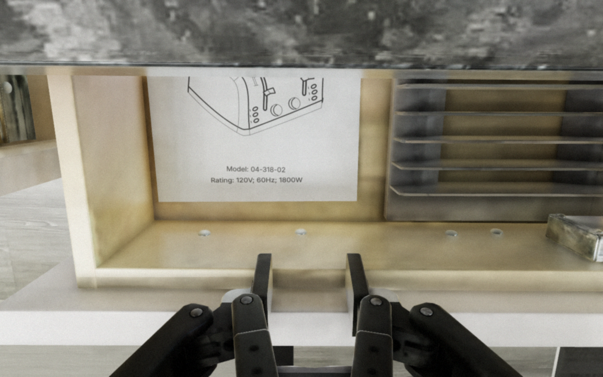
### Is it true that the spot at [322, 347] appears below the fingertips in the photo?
yes

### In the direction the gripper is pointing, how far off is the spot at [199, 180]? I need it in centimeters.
approx. 8.2 cm

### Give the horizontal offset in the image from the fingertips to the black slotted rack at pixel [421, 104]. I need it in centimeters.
right: 7.6 cm

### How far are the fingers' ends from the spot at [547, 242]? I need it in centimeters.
approx. 16.0 cm

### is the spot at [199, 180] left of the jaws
yes

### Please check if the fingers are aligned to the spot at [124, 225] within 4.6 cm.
no

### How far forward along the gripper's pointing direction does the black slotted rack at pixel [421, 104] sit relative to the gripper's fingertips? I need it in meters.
approx. 0.079 m

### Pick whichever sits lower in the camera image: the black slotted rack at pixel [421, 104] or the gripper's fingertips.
the gripper's fingertips

